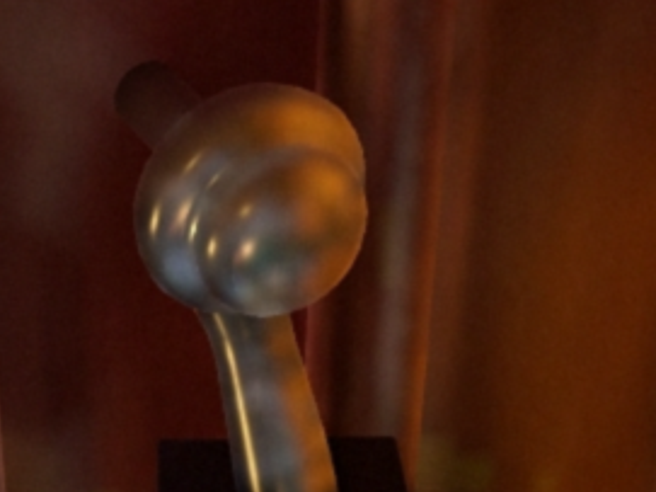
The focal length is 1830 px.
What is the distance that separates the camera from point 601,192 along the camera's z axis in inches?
6.82

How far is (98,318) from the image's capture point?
0.532ft

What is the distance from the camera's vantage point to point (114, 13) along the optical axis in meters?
0.146

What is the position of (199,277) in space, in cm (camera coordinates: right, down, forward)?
(-1.0, 0.2, 13.6)

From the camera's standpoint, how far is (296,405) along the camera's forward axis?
0.145m

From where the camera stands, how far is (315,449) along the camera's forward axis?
146 mm

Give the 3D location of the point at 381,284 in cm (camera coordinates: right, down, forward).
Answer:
(0.5, 0.3, 16.4)

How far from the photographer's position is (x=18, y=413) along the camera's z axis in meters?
0.163

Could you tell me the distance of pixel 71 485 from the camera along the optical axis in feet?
0.563

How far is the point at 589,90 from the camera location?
0.165 m

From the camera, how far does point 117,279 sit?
0.528 ft
